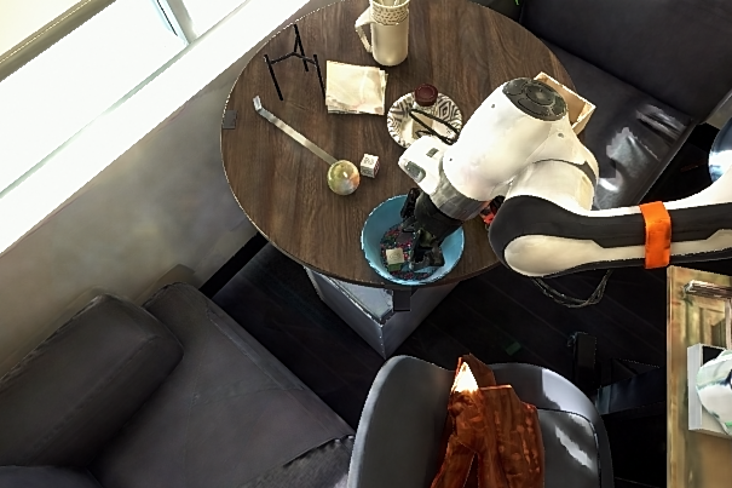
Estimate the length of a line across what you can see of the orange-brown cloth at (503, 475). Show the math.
True size ≈ 31.3 cm
Edge pixels: (436, 459), (544, 485)
Size in pixels = sqrt((544 - 436)^2 + (485 - 459)^2) = 111 px
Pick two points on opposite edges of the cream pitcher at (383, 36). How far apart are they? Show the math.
True size ≈ 10.8 cm
Edge pixels: (359, 35), (407, 37)
Size in pixels = sqrt((407 - 359)^2 + (37 - 35)^2) = 48 px
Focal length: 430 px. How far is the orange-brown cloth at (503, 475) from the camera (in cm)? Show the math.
Distance = focal length * true size / size in pixels = 430 * 31.3 / 111 = 121.3 cm
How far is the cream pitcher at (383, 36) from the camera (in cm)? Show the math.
Distance = focal length * true size / size in pixels = 430 * 10.8 / 48 = 96.8 cm
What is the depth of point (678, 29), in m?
1.50
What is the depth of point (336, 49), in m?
0.99
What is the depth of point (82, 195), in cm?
113.5
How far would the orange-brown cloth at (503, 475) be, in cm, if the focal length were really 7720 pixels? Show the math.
Distance = focal length * true size / size in pixels = 7720 * 31.3 / 111 = 2176.9 cm
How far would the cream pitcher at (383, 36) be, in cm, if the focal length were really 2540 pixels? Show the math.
Distance = focal length * true size / size in pixels = 2540 * 10.8 / 48 = 571.5 cm
